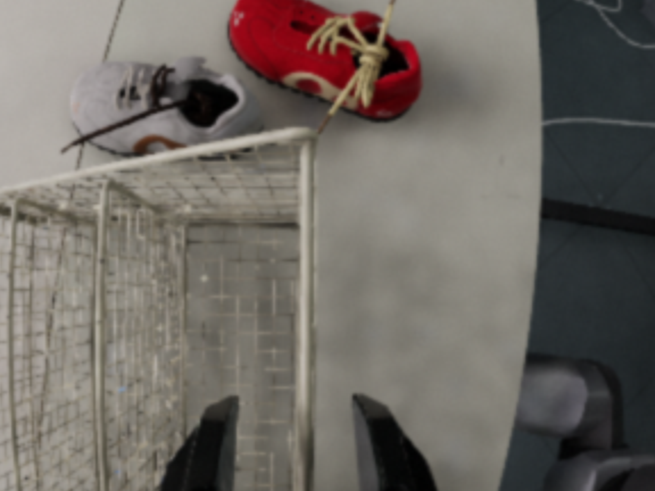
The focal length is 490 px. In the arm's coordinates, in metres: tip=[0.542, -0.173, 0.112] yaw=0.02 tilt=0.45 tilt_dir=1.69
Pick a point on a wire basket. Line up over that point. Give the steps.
Wire basket: pixel (98, 358)
Going straight down, the gripper lands at: (300, 341)
Offset right in the image ≈ -0.081 m
Offset up in the image ≈ 0.008 m (measured in the arm's xy plane; from this camera angle, the point appears below the landing spot)
Image right, in the arm's axes = (cos(yaw), sin(yaw)) = (cos(0.02), sin(0.02)) = (1.000, 0.020)
Image up, in the arm's axes = (-sin(yaw), cos(yaw)) = (-0.020, 1.000)
Move = offset right * image right + offset up * image up = -0.081 * (1.000, 0.020) + 0.008 * (-0.020, 1.000) = (-0.081, 0.006) m
Goal = tip + move = (0.542, -0.173) + (-0.081, 0.006) = (0.461, -0.167) m
Distance to move = sqrt((-0.081)^2 + 0.006^2) = 0.081 m
Already lined up (within 0.02 m)? 0.081 >= 0.02, so no
